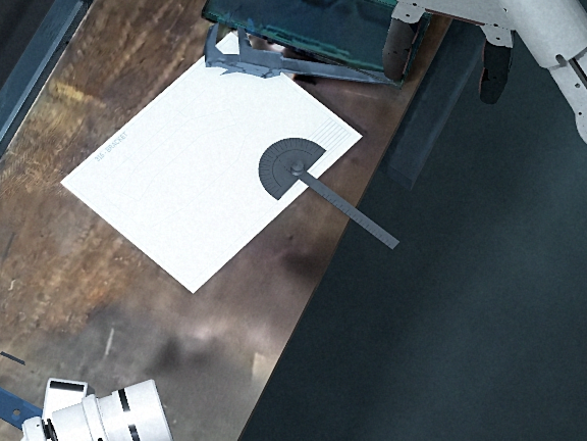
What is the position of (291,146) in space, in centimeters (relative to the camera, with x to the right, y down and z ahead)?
(-0.2, -8.9, 345.4)

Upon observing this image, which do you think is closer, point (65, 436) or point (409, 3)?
point (65, 436)

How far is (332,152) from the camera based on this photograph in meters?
3.457

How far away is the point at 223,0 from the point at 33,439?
1058 millimetres

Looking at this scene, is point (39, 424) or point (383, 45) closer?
point (39, 424)

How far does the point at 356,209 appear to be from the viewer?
341.9 centimetres

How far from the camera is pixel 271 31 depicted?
3537mm

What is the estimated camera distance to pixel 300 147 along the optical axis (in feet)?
11.334

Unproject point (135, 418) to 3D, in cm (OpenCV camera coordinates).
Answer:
(-14.4, 17.9, 262.0)

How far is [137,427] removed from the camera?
103.12 inches

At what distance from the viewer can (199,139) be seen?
345.5 centimetres

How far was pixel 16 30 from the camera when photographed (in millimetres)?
1552

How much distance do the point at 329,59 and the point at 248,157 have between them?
170 mm

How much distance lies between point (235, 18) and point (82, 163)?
280 mm

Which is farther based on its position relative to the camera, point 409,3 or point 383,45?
point 383,45

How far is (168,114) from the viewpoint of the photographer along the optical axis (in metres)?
3.469

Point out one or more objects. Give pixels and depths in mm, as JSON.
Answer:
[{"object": "white paper sheet", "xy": [210, 213], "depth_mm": 3404}, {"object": "protractor", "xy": [279, 162], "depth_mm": 3442}, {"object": "vernier caliper", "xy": [251, 58], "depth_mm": 3508}]

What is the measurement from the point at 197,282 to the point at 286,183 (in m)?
0.172
